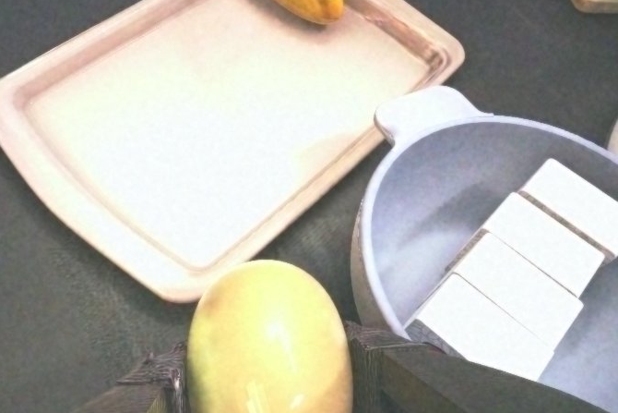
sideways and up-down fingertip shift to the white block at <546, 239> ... 10.0 cm right, then 1.4 cm up
